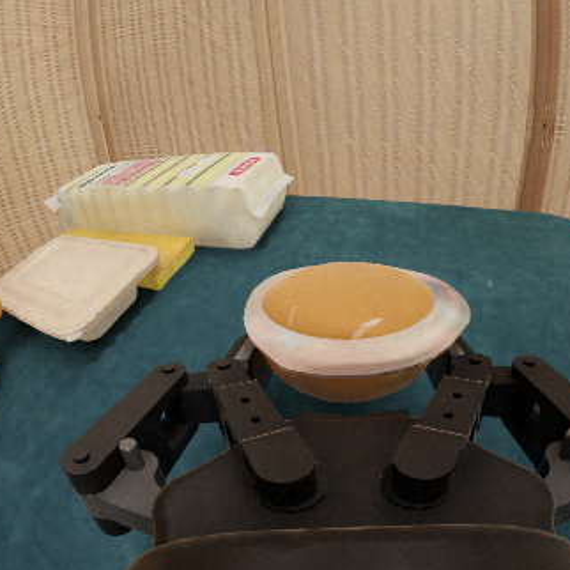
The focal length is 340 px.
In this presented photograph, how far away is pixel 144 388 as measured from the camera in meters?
0.10

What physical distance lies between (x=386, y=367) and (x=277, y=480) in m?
0.05

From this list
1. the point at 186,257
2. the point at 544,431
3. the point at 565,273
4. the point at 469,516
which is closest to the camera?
the point at 469,516

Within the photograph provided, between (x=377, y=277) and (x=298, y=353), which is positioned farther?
(x=377, y=277)

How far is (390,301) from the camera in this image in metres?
0.11

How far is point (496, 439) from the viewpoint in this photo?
0.471 feet

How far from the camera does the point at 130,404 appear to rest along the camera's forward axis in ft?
0.30

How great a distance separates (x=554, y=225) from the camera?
29.4 cm

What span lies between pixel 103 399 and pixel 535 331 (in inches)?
11.78

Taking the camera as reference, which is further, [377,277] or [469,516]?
[377,277]

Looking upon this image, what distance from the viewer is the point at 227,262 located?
0.32 metres

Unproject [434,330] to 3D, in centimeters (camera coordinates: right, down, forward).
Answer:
(4.8, 1.6, 10.3)

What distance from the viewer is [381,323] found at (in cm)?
10.5

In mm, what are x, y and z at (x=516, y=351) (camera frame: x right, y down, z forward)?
(147, 49, 185)

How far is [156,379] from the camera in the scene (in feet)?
0.34

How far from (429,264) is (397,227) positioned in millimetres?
74

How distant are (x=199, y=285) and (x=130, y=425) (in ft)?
0.73
